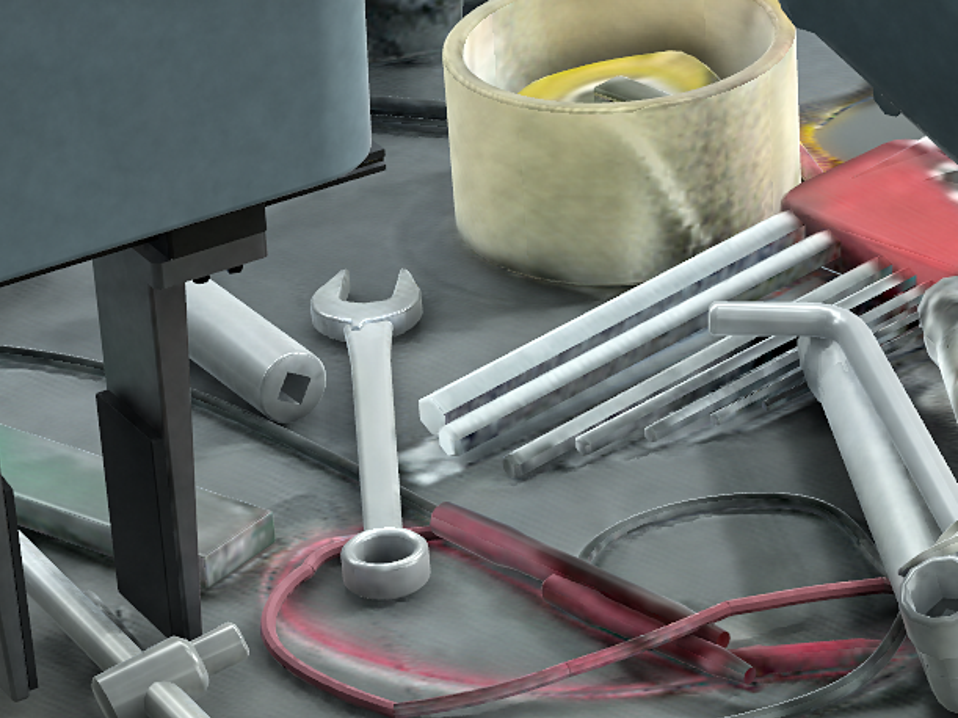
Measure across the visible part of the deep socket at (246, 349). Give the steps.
True size ≈ 1.9 cm
Edge pixels: (222, 382), (268, 321)
Size in the image = √((268 - 222)² + (382 - 321)²) = 76 px
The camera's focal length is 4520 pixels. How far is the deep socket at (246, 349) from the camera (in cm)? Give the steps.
Depth = focal length · true size / size in the image = 4520 · 1.9 / 76 = 113.0 cm
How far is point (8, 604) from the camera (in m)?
0.982
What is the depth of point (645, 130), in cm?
112.5
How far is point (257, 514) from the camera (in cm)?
105.1
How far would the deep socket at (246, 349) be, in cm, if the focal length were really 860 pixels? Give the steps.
Depth = focal length · true size / size in the image = 860 · 1.9 / 76 = 21.5 cm
